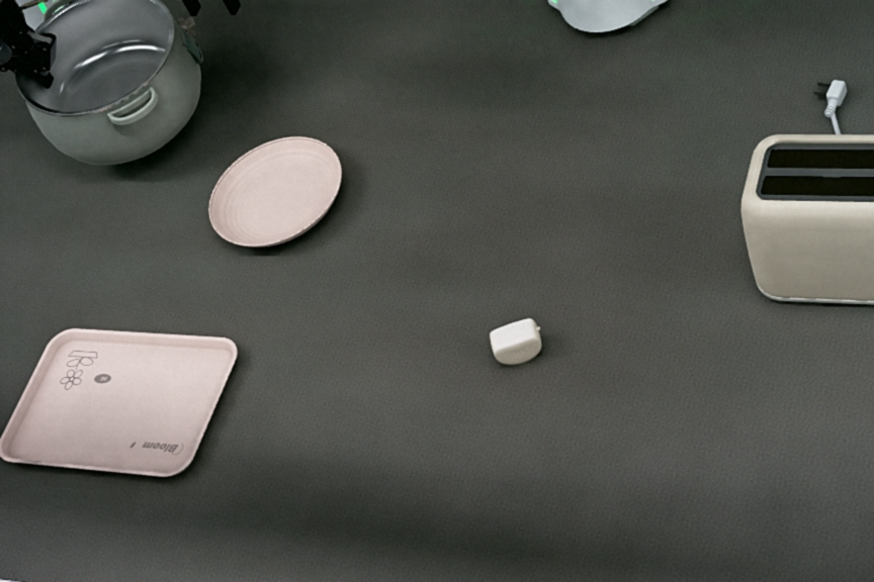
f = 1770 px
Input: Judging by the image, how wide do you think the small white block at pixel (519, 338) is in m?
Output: 0.06 m.
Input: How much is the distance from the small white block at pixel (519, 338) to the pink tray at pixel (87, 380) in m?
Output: 0.63 m.
